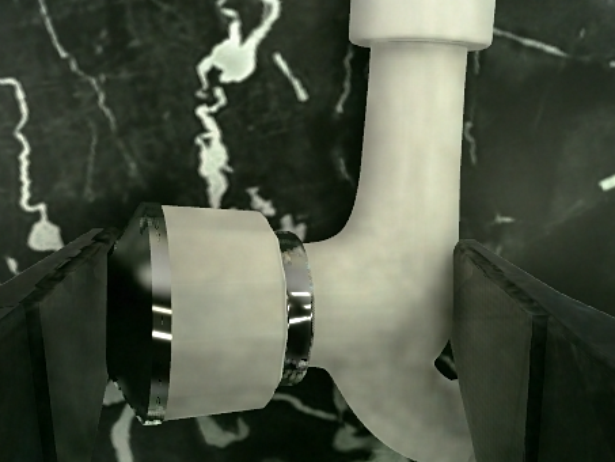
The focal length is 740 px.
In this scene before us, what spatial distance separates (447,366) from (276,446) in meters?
0.044

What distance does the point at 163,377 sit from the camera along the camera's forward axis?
11.9 cm

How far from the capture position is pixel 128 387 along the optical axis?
4.93 inches

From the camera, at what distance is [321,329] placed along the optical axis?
0.440 feet

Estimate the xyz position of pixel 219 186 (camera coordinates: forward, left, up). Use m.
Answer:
(0.160, 0.019, 0.010)

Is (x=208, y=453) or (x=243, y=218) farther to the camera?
(x=208, y=453)

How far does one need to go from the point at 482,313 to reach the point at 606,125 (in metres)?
0.062

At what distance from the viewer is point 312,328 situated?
0.131 meters

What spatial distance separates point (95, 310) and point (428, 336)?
0.063 metres

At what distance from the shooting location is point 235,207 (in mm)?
161

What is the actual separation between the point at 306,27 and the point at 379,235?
1.89 inches

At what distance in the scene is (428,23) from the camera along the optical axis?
130 millimetres

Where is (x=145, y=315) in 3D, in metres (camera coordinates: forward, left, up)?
(0.118, 0.026, -0.014)

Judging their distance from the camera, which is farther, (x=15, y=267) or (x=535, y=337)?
(x=15, y=267)

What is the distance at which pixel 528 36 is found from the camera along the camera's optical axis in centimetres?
15.7

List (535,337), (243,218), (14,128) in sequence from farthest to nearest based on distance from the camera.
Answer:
1. (14,128)
2. (243,218)
3. (535,337)

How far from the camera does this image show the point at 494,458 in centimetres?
12.4
